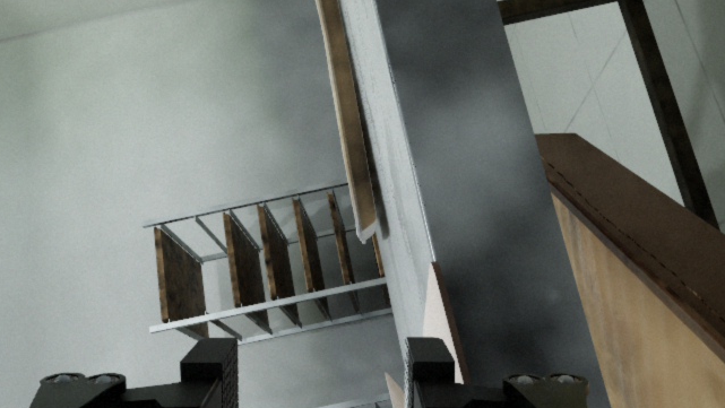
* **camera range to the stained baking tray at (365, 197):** 21 inches
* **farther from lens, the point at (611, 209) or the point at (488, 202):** the point at (611, 209)
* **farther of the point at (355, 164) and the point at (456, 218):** the point at (355, 164)
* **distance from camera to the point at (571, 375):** 4 inches
